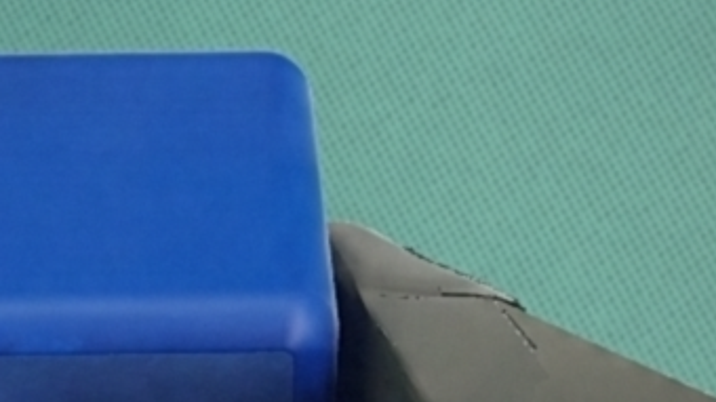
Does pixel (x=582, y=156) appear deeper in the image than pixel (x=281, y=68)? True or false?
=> True
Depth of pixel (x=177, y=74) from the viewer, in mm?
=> 163 millimetres
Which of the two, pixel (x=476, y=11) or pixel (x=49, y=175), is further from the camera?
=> Pixel (x=476, y=11)
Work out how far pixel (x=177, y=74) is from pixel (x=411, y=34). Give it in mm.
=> 164 millimetres
